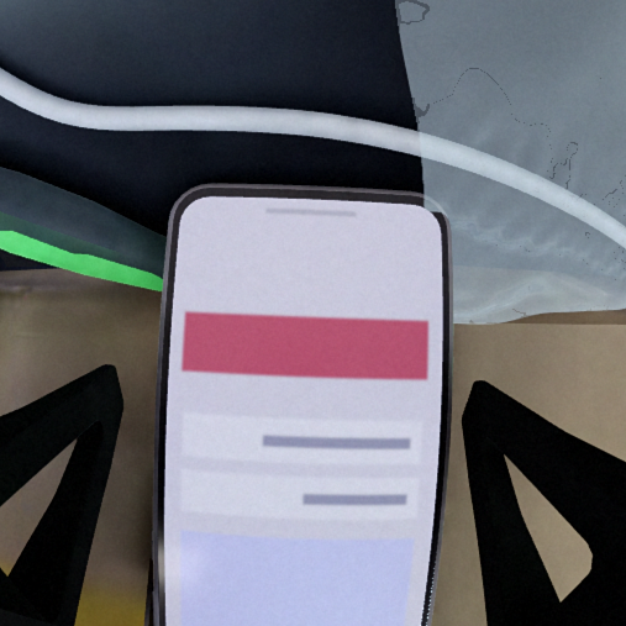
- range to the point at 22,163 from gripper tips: 10.1cm
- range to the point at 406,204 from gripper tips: 5.7cm
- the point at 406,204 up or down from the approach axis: up
